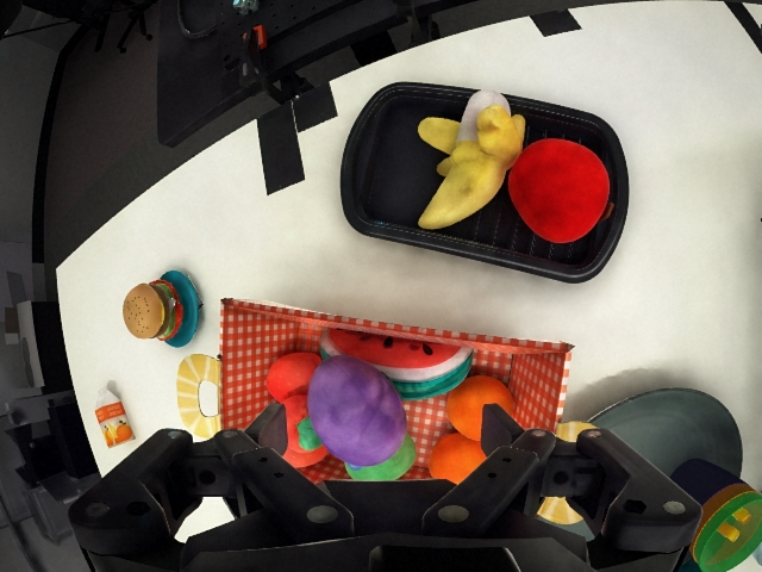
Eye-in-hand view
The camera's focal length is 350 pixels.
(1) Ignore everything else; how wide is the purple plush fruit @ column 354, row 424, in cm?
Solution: Around 7.9 cm
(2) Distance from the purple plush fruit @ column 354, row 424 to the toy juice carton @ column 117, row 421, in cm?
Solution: Around 48.5 cm
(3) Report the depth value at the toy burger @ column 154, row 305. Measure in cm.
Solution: Around 35.3 cm
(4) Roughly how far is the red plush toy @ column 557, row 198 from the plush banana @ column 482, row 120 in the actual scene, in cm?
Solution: Around 7.3 cm
